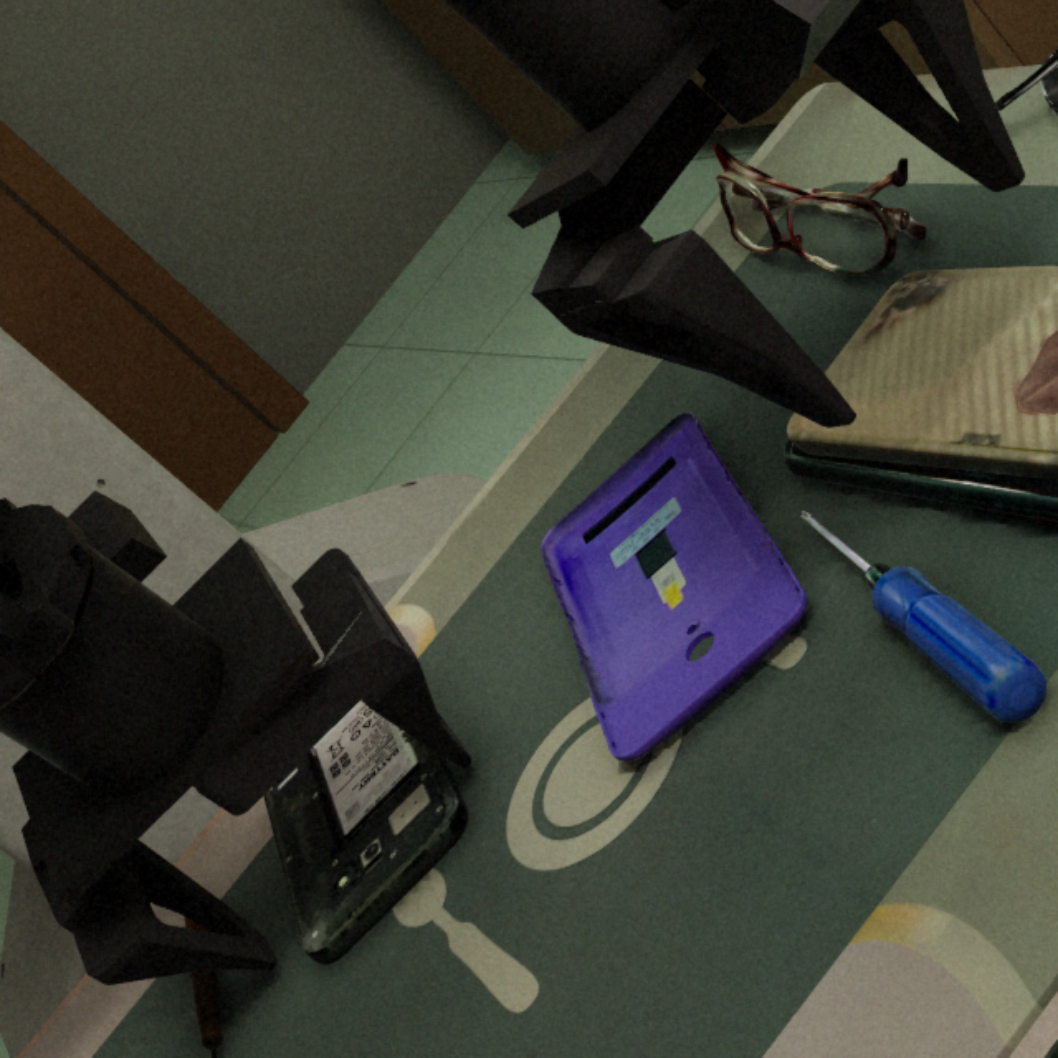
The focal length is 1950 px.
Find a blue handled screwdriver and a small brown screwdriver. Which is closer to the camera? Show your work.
Blue handled screwdriver: at (1002, 676), depth ≈ 46.4 cm
Small brown screwdriver: at (212, 1024), depth ≈ 63.7 cm
Comparison: 46.4 < 63.7
Closer to the camera: blue handled screwdriver
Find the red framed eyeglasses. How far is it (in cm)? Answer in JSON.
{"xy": [850, 220], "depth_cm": 66.4}
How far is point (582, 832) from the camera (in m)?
0.573
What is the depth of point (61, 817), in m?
0.577
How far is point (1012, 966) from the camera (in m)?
0.424
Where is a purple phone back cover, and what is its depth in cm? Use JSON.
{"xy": [625, 582], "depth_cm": 64.6}
